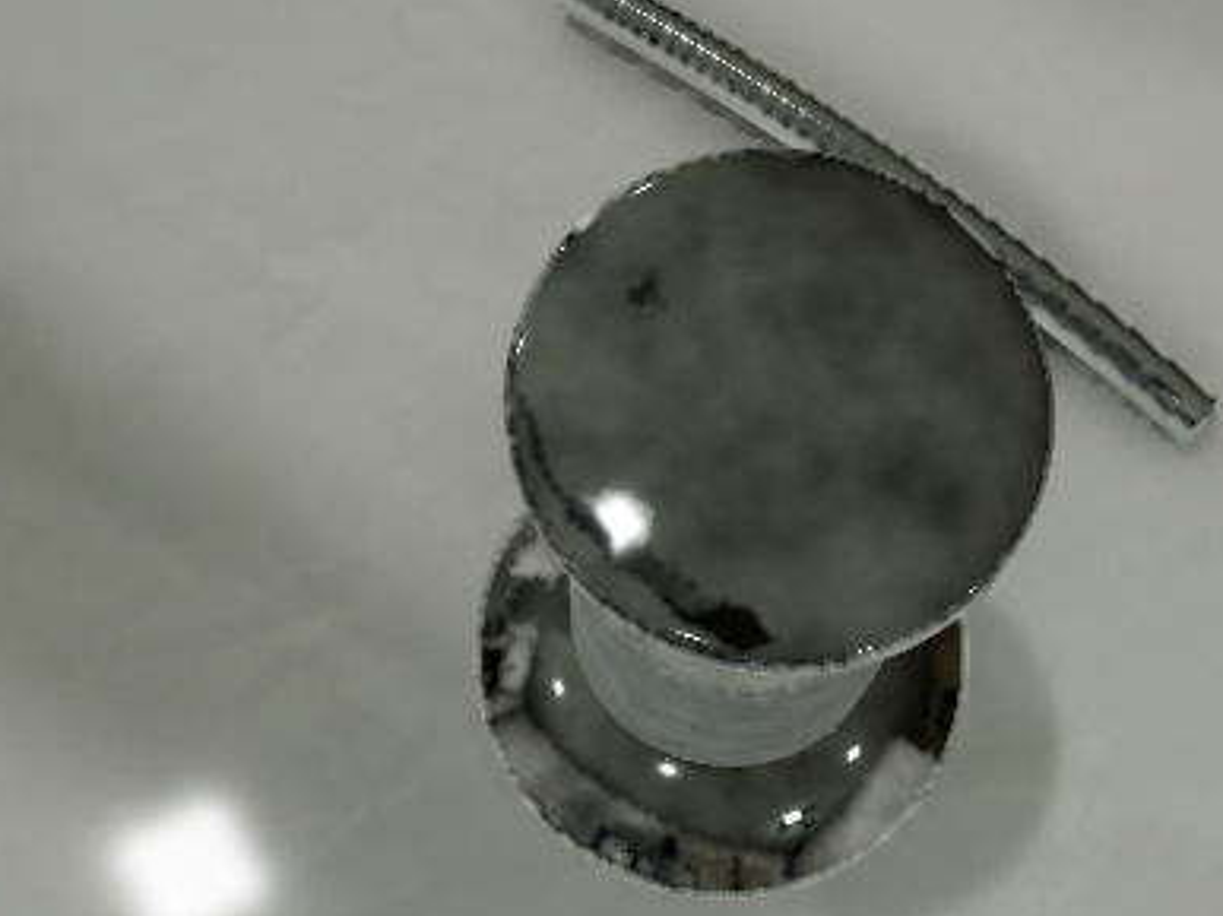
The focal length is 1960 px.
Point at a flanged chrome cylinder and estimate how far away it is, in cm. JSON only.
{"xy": [838, 438], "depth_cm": 13.2}
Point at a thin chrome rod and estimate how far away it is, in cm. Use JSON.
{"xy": [749, 87], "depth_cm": 21.6}
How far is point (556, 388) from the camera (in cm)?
13.1
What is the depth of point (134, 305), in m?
0.207
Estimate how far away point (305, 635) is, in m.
0.202
